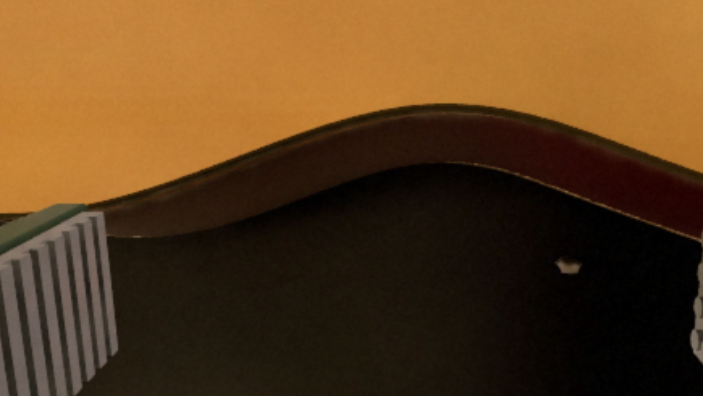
[request] Tell me the distance from the viewpoint to point x=437, y=68.
[reply] 17.5 cm, roughly.
[request] Estimate depth: point x=632, y=241.
[reply] 25.3 cm from the camera.
[request] Length of the straight line joining point x=595, y=353 and point x=348, y=201?
[reply] Just about 10.2 cm.
[request] What's the depth of point x=661, y=251 in this frame?
[reply] Depth: 25.2 cm.
[request] How far is point x=437, y=68 to point x=632, y=241?
[reply] It's about 12.0 cm.
